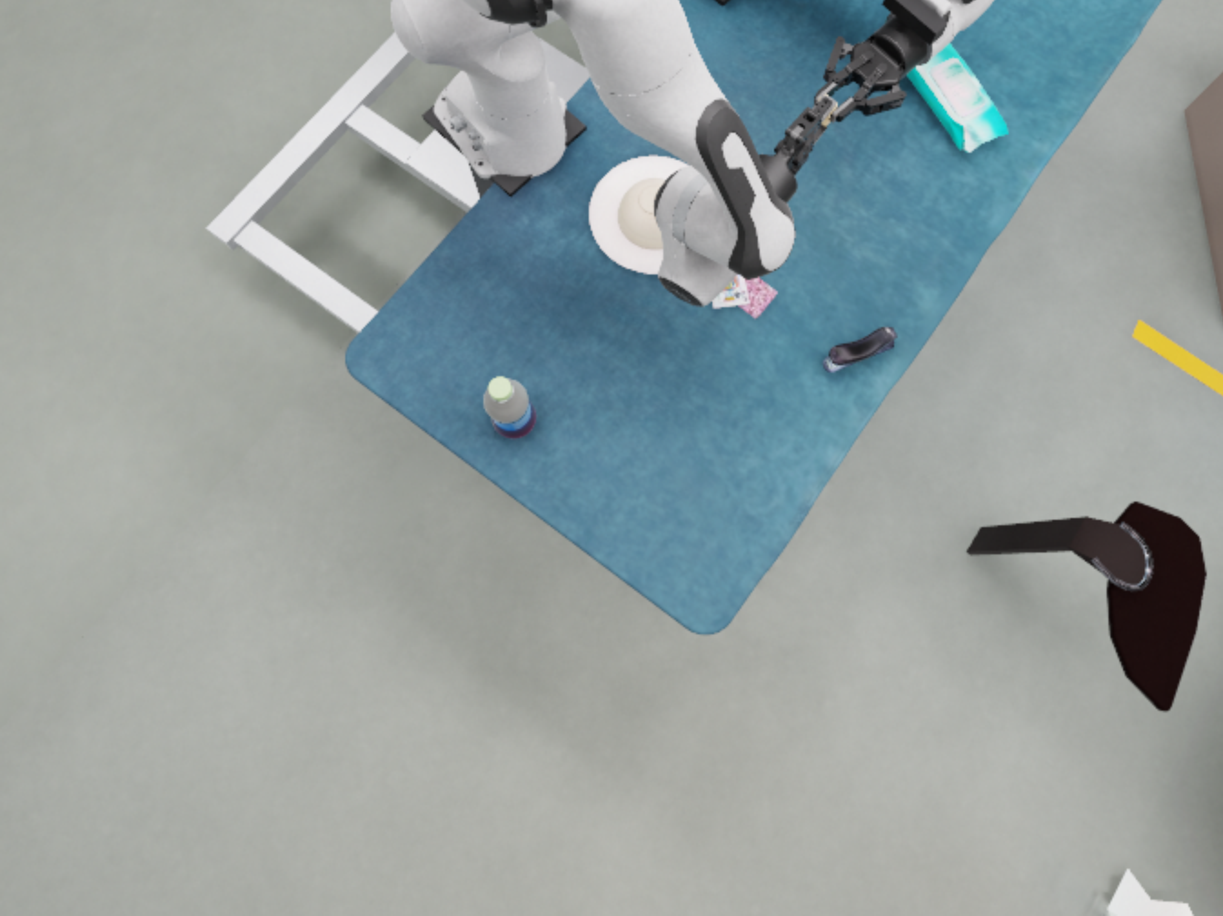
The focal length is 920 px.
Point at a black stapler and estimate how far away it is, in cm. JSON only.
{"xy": [858, 349], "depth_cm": 135.8}
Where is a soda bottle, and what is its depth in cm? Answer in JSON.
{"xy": [522, 413], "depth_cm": 125.8}
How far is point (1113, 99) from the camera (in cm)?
239.1
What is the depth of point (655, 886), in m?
1.843
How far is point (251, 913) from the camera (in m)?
1.807
